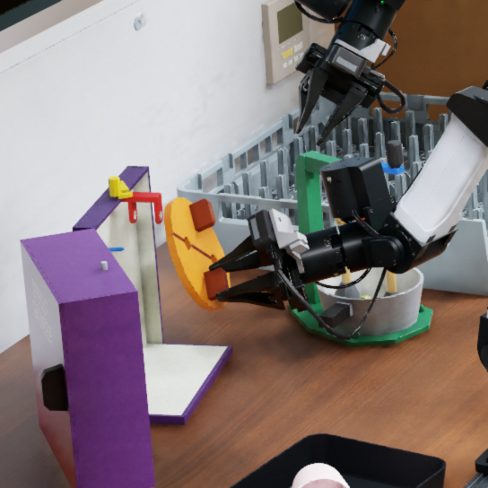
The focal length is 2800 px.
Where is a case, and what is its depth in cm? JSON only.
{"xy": [82, 333], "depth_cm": 307.8}
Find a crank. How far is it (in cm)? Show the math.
Location: (393, 164)
Edge pixels: (390, 140), (393, 173)
Span in pixels = sqrt((393 - 390)**2 + (173 - 140)**2) = 33 px
Real span ~ 4.2 cm
Depth = focal length * real span / span in pixels = 2800 * 4.2 / 33 = 356.4 cm
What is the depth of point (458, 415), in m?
3.30
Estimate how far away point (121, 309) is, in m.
3.08
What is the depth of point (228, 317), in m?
3.66
